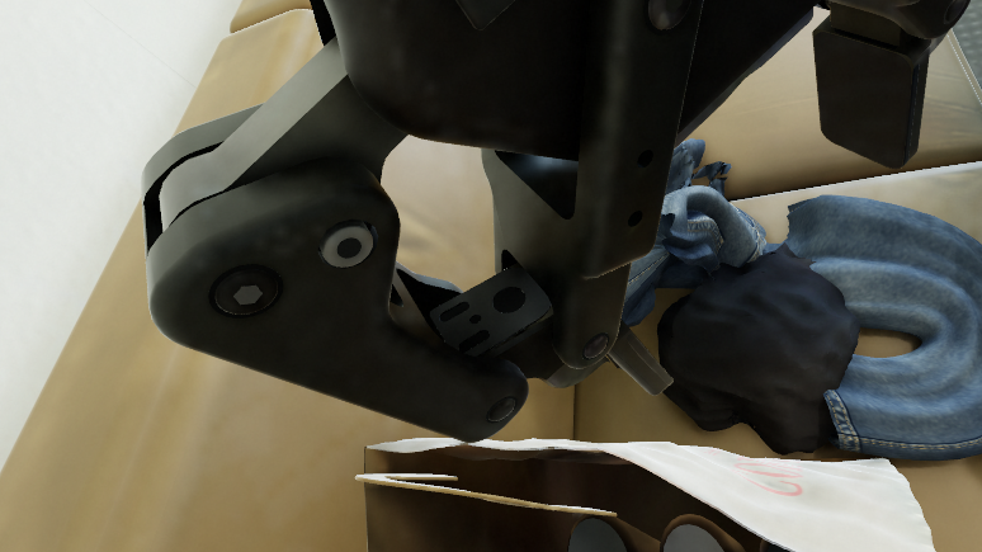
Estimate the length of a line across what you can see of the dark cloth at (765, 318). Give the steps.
True size ≈ 20.4 cm
Opposite edges: (730, 427), (788, 247)
Size in the image = √((788 − 730)² + (427 − 247)²) = 189 px
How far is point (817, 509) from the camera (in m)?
0.259
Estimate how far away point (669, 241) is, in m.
0.523
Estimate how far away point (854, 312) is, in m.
0.528
